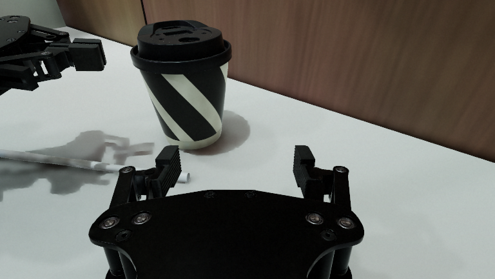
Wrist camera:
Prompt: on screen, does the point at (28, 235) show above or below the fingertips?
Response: below

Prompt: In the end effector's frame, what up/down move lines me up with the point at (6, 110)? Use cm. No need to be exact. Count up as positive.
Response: -2

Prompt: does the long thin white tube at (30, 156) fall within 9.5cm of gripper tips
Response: no

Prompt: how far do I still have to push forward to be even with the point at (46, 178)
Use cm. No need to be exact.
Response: 5

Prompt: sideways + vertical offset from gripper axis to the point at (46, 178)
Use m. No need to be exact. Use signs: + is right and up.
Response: (-0.17, -0.05)

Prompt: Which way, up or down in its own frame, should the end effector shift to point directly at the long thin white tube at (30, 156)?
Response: down

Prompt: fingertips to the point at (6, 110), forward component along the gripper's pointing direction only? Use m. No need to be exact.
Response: 0.16

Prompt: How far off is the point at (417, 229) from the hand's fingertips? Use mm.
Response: 153

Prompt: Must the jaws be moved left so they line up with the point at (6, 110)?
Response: yes

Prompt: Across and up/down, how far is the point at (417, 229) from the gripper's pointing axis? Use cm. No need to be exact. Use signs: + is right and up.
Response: (14, -7)

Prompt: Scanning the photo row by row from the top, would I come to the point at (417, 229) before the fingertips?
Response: no

